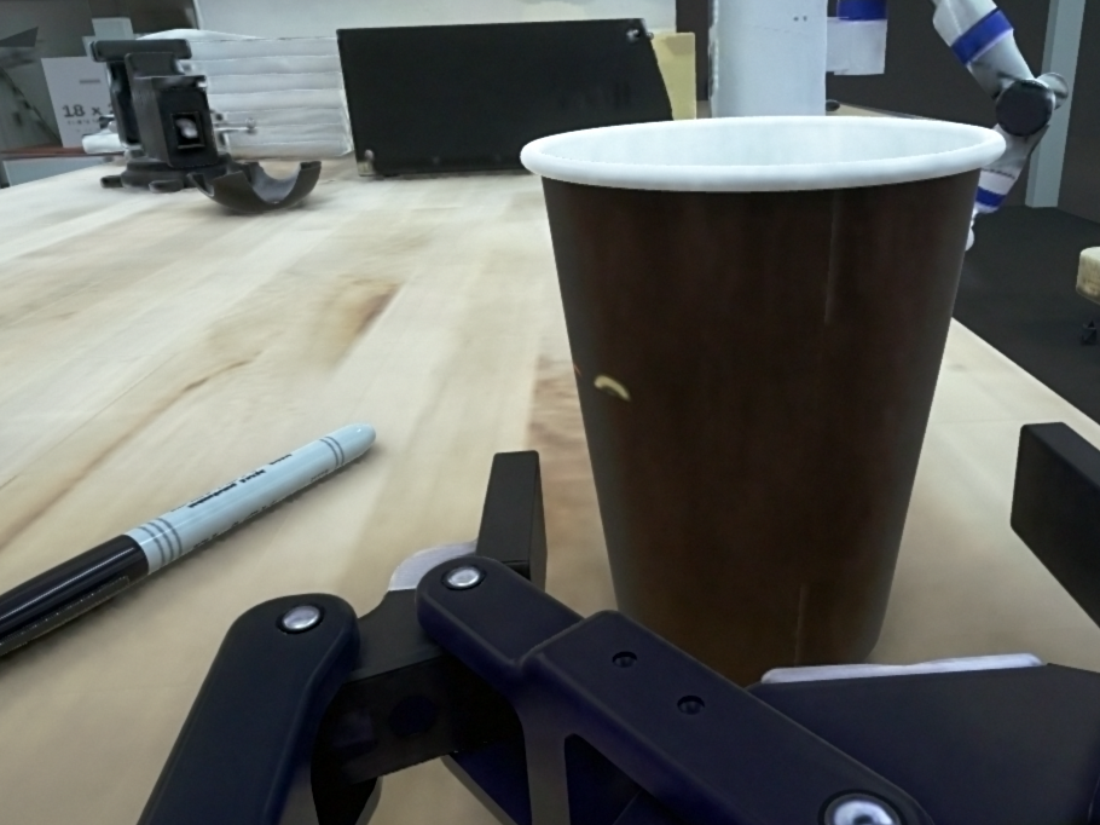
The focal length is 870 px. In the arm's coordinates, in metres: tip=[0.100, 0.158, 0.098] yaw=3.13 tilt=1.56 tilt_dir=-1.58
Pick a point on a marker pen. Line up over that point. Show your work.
Marker pen: at (261, 483)
Going straight down, the gripper lands at: (764, 629)
Offset right in the picture ≈ -0.132 m
Offset up in the picture ≈ 0.080 m
Picture right, in the arm's axes = (cos(yaw), sin(yaw)) = (cos(3.13), sin(3.13)) = (-1.000, 0.012)
Picture up, in the arm's axes = (-sin(yaw), cos(yaw)) = (-0.012, -1.000)
Move = offset right · picture right + offset up · picture up = -0.132 · (-1.000, 0.012) + 0.080 · (-0.012, -1.000) = (0.131, -0.082) m
New position = tip + move = (0.100, 0.158) + (0.131, -0.082) = (0.231, 0.076) m
Length of the move = √(0.131² + (-0.082)²) = 0.155 m
Lined up to begin with (within 0.02 m)? 0.155 ≥ 0.02, so no
